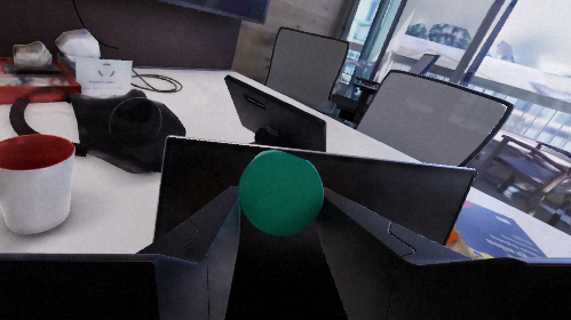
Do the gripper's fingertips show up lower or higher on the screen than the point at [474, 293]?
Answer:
Higher.
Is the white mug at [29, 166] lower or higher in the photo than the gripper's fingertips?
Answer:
Higher.
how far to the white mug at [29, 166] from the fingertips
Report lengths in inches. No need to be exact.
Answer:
About 16 inches.
